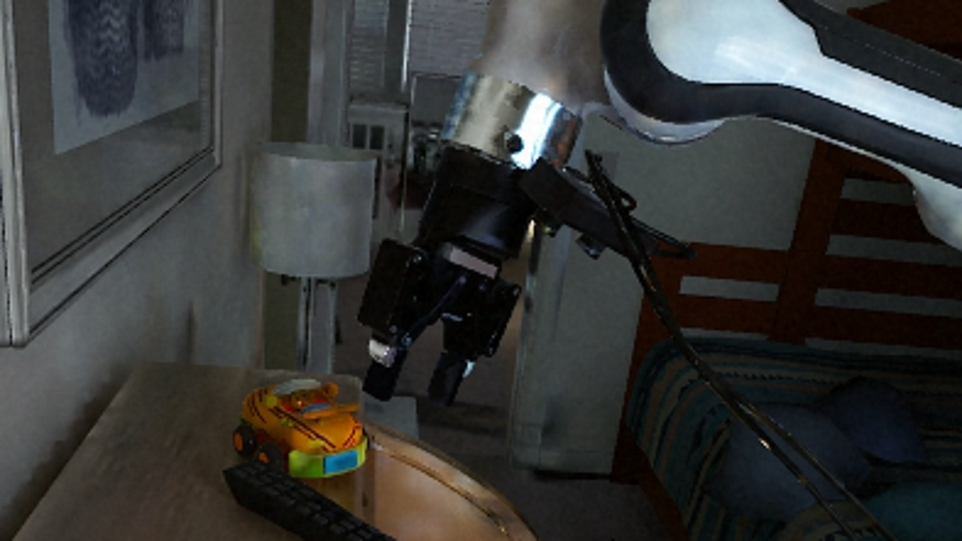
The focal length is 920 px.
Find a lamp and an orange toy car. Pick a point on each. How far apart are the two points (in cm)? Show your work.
Lamp: at (312, 231), depth ≈ 180.8 cm
Orange toy car: at (304, 427), depth ≈ 74.9 cm
Offset across the image ≈ 39.6 cm
Depth offset = 180.8 − 74.9 = 105.9 cm
Distance = √(offset across the image² + depth offset²) = √(39.6² + 105.9²) = 113.1 cm
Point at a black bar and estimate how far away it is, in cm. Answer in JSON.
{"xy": [341, 534], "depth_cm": 65.1}
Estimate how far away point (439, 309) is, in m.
0.613
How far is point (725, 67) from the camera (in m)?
0.492
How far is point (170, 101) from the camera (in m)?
1.142
